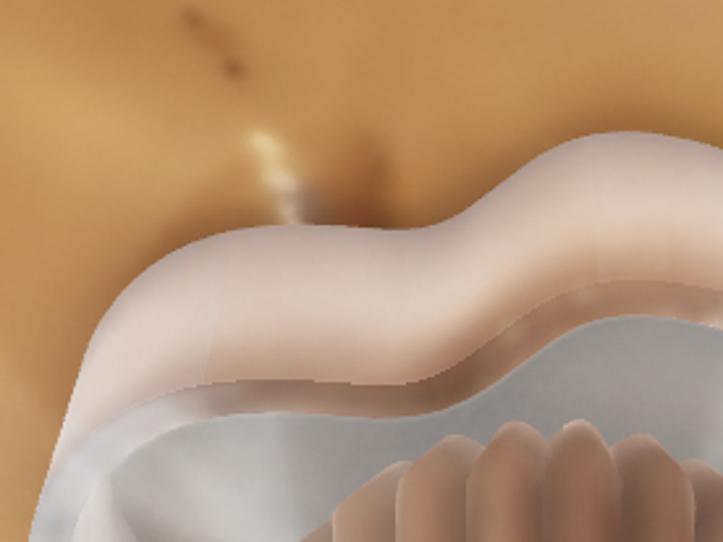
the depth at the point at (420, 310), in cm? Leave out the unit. 18.2
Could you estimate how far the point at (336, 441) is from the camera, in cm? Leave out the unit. 19.9
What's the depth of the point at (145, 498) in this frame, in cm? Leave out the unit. 20.4
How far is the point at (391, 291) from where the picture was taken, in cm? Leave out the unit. 18.5
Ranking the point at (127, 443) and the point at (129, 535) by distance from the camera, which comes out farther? point at (129, 535)
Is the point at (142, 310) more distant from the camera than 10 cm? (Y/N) Y.
